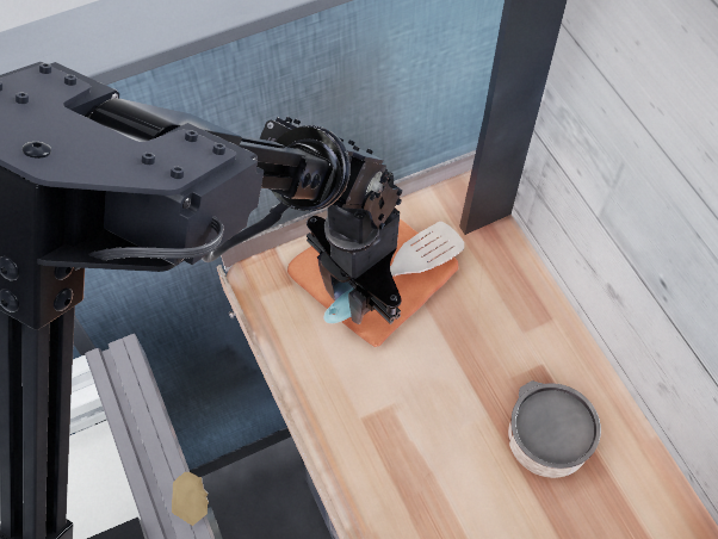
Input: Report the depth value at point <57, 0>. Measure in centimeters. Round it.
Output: ~168 cm.
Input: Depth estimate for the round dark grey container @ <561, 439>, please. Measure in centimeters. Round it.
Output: ~66 cm.
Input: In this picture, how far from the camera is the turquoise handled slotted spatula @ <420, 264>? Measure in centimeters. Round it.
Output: ~74 cm.
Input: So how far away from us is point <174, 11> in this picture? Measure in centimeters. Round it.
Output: ~59 cm.
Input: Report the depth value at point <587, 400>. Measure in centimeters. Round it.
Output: ~68 cm.
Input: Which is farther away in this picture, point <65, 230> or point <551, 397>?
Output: Point <551, 397>.
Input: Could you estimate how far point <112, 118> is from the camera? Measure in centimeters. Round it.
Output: ~33 cm.
